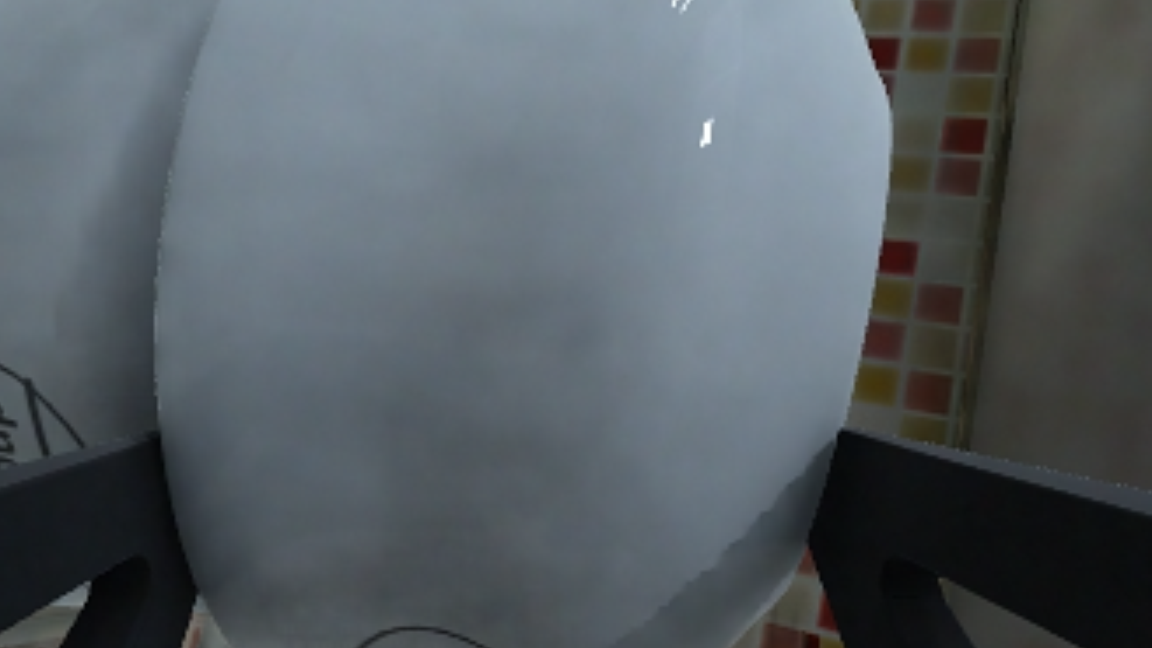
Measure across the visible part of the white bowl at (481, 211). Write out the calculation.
Real span: about 6.7 cm
Edge pixels: (161, 220), (864, 326)
Span in the image = sqrt((864 - 161)^2 + (326 - 220)^2) = 711 px
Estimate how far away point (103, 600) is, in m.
0.063
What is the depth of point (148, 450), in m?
0.063
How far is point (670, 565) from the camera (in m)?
0.061
